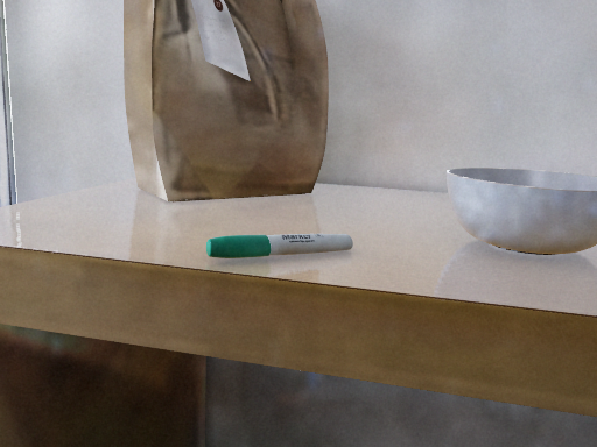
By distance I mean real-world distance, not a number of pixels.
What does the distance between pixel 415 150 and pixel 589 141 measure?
0.267 m

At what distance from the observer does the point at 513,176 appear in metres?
0.642

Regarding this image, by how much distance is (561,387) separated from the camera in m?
0.390

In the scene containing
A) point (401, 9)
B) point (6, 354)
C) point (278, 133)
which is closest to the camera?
point (6, 354)

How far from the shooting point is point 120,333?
1.548ft

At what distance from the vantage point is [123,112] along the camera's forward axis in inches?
41.05

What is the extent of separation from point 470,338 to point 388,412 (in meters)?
0.689

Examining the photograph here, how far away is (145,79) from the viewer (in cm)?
79.5

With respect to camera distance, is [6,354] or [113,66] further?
[113,66]

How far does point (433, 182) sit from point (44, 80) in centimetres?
76.5

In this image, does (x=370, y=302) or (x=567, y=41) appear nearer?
(x=370, y=302)

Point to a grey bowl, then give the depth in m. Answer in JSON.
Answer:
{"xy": [504, 217], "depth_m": 0.503}

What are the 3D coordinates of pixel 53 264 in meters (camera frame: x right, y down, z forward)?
(-0.212, 0.036, 0.475)

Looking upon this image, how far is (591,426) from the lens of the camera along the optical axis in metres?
0.946

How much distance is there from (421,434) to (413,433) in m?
0.015

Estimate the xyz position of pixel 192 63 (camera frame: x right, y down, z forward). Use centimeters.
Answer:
(-14.6, -22.1, 75.7)

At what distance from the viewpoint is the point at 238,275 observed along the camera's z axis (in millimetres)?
434

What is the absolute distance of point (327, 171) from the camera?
97.0cm

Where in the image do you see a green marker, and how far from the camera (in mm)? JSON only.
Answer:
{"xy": [290, 241], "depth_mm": 487}
